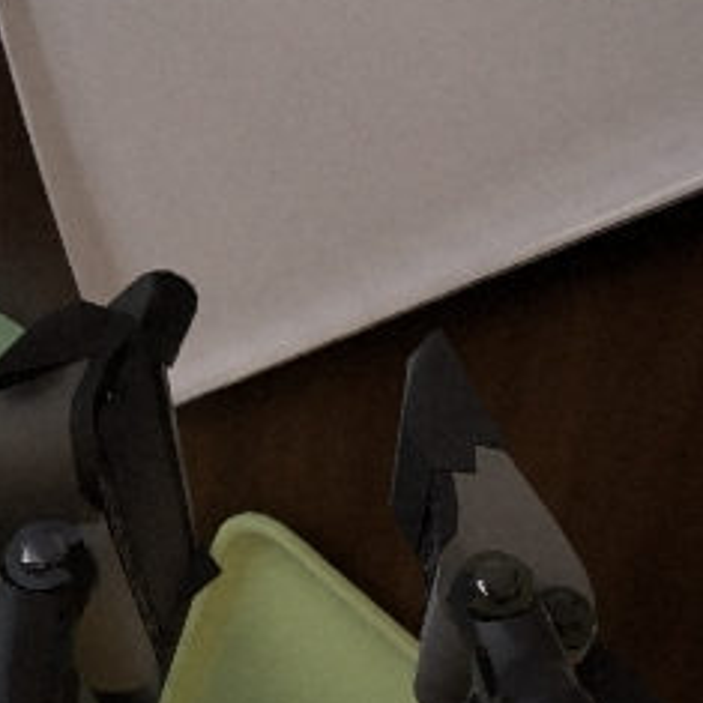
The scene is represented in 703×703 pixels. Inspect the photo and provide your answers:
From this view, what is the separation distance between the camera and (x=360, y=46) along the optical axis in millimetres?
195

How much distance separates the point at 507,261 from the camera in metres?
0.17

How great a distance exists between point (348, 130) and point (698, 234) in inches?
3.83

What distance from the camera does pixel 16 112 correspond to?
0.31 m

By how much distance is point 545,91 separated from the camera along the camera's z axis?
16.9 cm

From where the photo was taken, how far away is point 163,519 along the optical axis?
0.361 feet

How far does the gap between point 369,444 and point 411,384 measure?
0.375ft

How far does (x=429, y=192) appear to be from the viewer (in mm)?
194

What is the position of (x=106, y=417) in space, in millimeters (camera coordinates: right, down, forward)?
(-28, 8, 85)

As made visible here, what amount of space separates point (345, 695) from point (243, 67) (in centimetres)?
21.7

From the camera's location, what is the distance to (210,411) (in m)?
0.27

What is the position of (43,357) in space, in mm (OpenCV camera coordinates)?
(-36, 1, 84)

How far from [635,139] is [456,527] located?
4.16 inches

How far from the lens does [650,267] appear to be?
166 millimetres

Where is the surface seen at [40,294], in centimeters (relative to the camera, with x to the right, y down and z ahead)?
(-14.0, -2.6, 32.5)

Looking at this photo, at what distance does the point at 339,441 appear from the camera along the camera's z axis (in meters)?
0.24

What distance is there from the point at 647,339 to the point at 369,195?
8.3 cm

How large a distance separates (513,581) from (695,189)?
9.9cm
